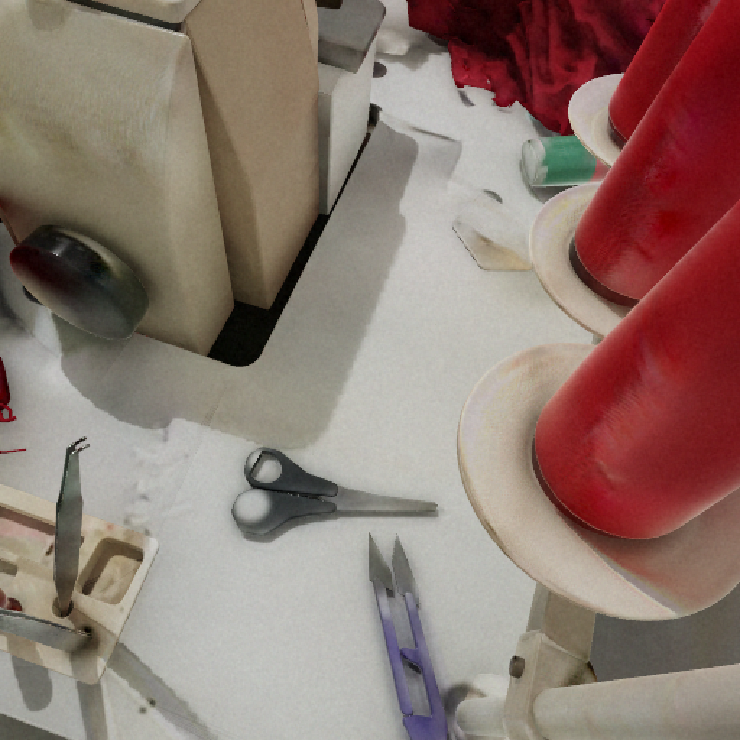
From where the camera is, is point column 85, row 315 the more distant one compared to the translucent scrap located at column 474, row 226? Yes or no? No.
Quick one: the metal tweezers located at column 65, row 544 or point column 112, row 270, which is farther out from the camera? point column 112, row 270
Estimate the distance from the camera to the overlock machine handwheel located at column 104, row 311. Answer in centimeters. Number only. 34.8
